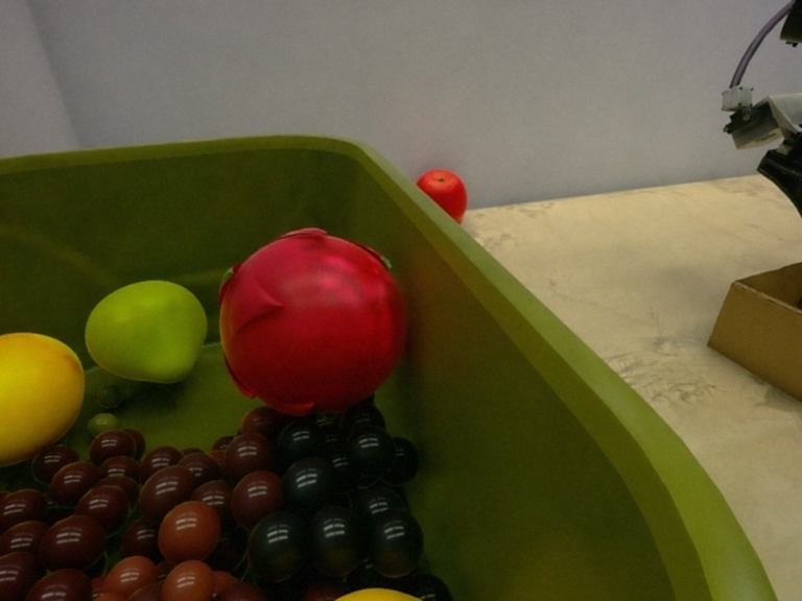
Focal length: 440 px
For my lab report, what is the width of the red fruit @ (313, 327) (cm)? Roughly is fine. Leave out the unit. 8
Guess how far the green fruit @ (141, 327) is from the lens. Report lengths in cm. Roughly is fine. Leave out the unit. 27
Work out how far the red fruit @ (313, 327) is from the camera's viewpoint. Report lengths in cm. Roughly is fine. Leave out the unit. 17
